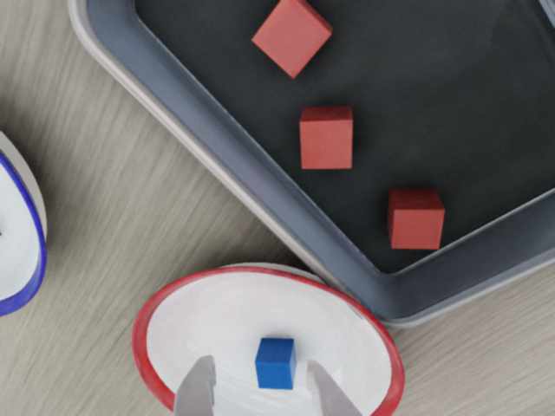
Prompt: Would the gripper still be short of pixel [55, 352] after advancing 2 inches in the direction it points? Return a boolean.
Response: True

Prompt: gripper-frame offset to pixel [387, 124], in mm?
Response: Right 50 millimetres, up 102 millimetres, forward 15 millimetres

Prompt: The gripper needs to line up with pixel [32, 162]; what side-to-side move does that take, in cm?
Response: Left 12.0 centimetres

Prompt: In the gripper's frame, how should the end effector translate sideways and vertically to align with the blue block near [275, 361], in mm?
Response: Right 4 millimetres, down 24 millimetres

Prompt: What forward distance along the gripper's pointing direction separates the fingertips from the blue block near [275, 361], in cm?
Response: 3.7 centimetres

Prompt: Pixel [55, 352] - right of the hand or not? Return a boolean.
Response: False

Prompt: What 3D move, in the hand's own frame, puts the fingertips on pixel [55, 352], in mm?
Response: Left 154 millimetres, down 59 millimetres, forward 98 millimetres

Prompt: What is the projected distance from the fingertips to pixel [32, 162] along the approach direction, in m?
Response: 0.049 metres

